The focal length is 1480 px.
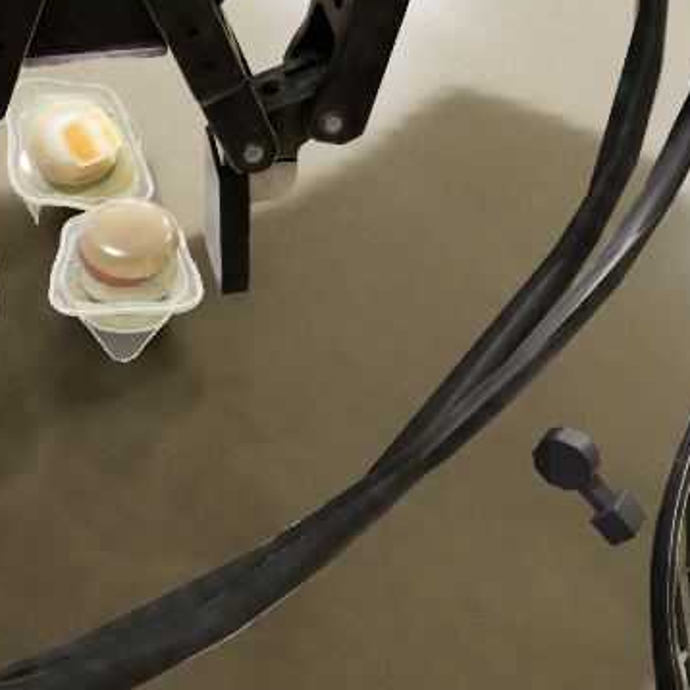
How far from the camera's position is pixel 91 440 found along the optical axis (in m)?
0.344

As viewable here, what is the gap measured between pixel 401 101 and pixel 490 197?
5.2 cm

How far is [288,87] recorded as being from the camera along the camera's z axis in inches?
13.09

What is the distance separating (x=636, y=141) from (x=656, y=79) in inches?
0.47

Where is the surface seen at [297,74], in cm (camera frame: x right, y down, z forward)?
(-1.1, -6.2, 33.8)

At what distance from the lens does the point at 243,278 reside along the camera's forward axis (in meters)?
0.357

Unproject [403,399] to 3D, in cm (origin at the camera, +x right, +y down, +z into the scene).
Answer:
(1.4, 1.3, 35.9)

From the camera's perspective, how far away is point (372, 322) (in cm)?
37.8

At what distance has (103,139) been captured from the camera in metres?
0.381

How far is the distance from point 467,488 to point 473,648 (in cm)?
4.3

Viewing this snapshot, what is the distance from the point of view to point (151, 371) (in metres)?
0.361

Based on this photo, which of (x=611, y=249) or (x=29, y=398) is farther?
(x=29, y=398)

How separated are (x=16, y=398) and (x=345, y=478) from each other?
81 millimetres

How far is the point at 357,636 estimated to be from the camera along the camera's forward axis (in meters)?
0.309

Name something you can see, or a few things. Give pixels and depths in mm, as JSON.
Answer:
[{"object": "wrapped snack", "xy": [126, 278], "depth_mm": 349}]

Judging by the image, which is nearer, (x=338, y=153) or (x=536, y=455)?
(x=536, y=455)

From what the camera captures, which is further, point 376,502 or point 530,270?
point 530,270

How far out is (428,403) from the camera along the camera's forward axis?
228 millimetres
